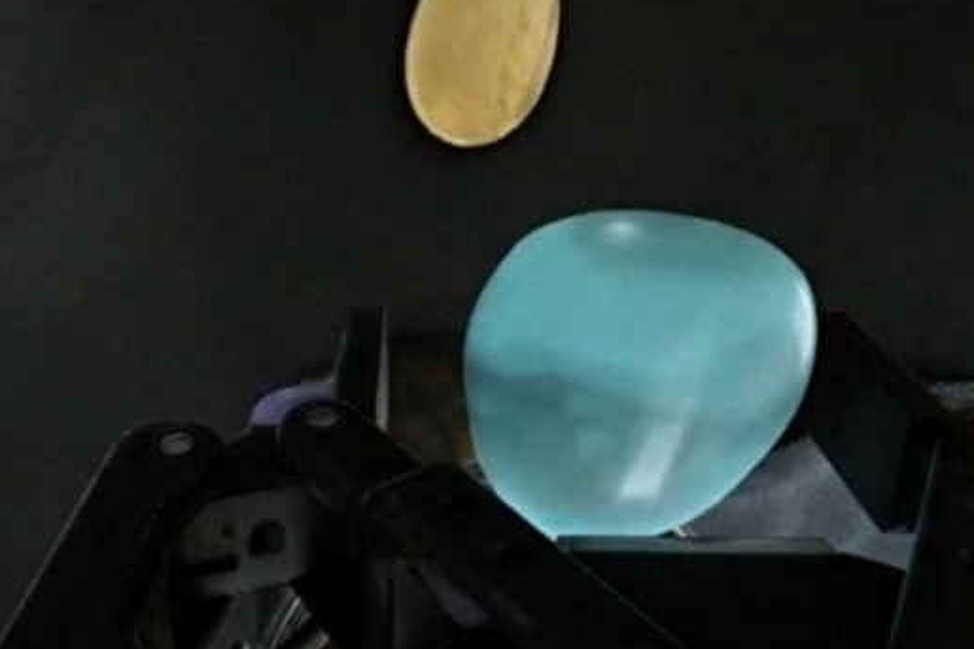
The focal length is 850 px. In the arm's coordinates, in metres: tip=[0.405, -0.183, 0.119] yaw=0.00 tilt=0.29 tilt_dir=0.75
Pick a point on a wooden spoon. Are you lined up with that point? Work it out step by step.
Wooden spoon: at (452, 69)
Going straight down, the gripper lands at: (396, 213)
Gap right in the image ≈ 0.022 m
Gap up in the image ≈ 0.062 m
Image right, in the arm's axes = (cos(yaw), sin(yaw)) = (cos(0.00), sin(0.00)) = (1.000, 0.000)
Image up, in the arm's axes = (-sin(yaw), cos(yaw)) = (0.000, 1.000)
Move = gap right · image right + gap up · image up = 0.022 · (1.000, 0.000) + 0.062 · (0.000, 1.000) = (0.022, 0.062) m
Target = tip + move = (0.405, -0.183) + (0.022, 0.062) = (0.427, -0.121) m
Length of the move = √(0.022² + 0.062²) = 0.066 m
Lined up (within 0.02 m)? 0.066 ≥ 0.02, so no
